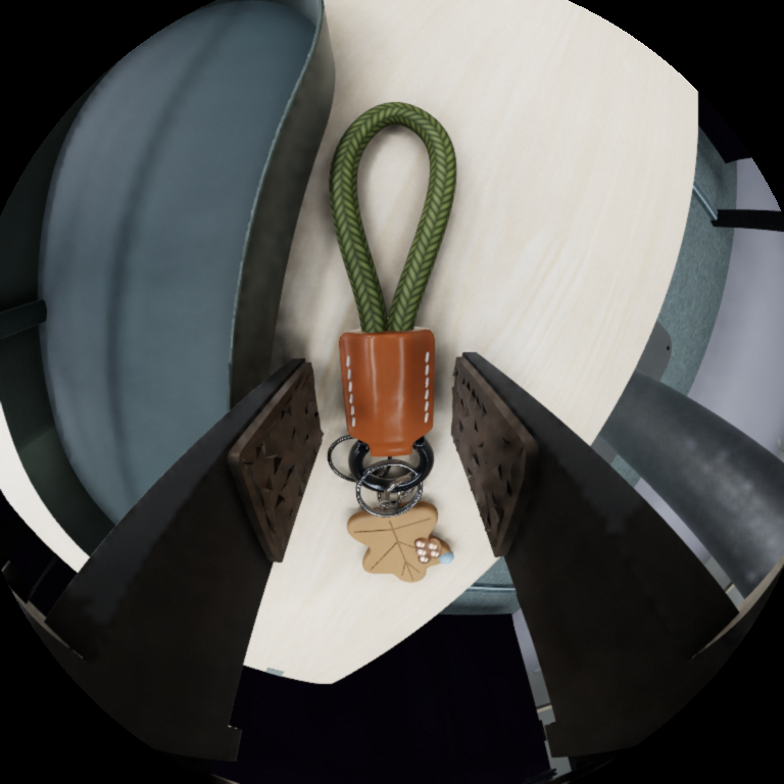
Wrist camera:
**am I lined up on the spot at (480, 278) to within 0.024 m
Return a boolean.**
False

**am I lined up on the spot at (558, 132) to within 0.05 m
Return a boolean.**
False

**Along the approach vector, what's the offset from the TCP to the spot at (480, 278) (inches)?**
0.4 in.

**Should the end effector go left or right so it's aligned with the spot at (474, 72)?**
Right.

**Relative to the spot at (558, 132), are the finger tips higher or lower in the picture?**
Lower.

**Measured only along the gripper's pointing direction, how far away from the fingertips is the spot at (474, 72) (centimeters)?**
1.0 cm.

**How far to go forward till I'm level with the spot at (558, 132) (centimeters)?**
1.0 cm.

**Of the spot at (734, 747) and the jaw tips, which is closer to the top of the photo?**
The jaw tips.

